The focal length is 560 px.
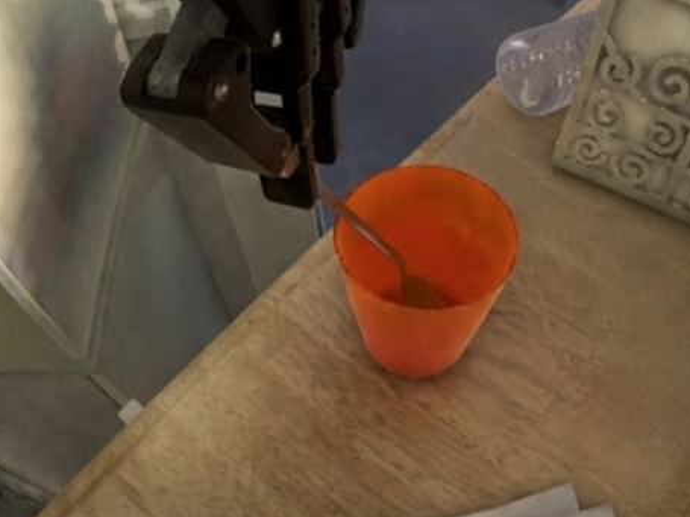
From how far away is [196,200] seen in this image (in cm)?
72.5

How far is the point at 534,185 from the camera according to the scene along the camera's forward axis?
0.352 m

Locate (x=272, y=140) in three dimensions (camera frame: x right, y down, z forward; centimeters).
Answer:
(-2.1, -3.4, 16.0)

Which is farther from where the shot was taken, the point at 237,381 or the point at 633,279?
the point at 633,279

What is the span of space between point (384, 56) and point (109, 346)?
1.726 metres

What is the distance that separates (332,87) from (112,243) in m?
0.297

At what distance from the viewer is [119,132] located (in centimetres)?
46.7

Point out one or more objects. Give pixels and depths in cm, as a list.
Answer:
- spoon [419, 285]: 27.2 cm

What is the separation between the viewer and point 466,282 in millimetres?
283

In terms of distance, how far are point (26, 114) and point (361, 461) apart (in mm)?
283

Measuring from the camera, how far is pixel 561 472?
0.801 ft

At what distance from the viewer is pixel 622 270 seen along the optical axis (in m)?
0.310

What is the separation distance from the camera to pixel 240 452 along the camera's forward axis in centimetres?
25.9

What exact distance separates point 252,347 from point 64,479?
595 millimetres

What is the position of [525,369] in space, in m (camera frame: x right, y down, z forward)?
(0.093, 0.058, 0.278)

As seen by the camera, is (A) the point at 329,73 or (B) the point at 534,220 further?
(B) the point at 534,220

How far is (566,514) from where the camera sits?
228 mm
